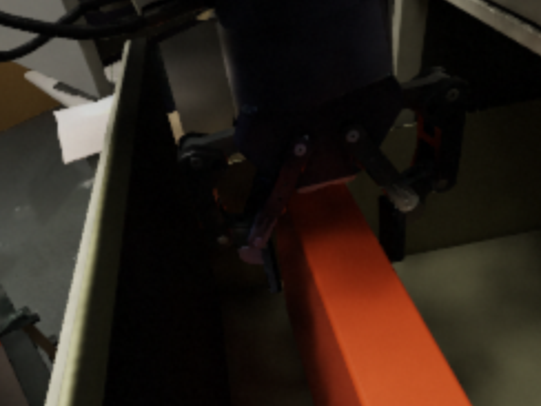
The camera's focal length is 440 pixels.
How much extra depth does point [486, 178] have over point [422, 402] in cm?
30.5 cm
Hey, which is nearer the camera, point [353, 265] or point [517, 362]?
Point [353, 265]
Check: point [147, 340] nearer than 26 cm to camera? Write 1 for yes and 0 for no.
1
Which of these is closer to the viewer: point [526, 58] or point [105, 238]?
Point [105, 238]
How far apart, point to point, are point [526, 58] and point [486, 178] in cm?
11.4 cm
